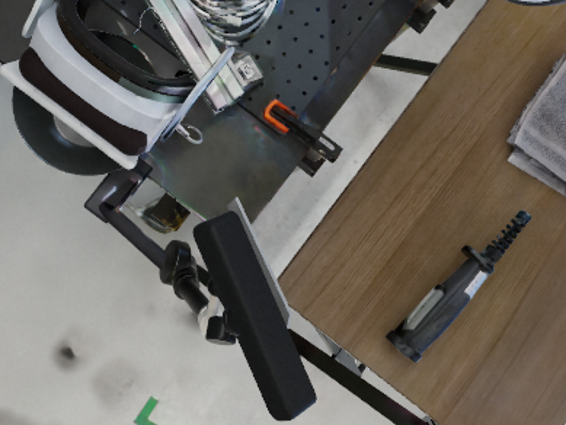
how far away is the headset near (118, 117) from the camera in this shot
73.7 centimeters.

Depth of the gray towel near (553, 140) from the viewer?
103.1 centimeters.

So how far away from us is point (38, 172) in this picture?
156.8 centimeters.

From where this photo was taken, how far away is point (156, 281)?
161.0 centimeters.

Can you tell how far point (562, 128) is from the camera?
102.8 centimeters.

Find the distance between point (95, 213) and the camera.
82.0 centimeters.

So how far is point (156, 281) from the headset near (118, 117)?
92.1 centimeters.

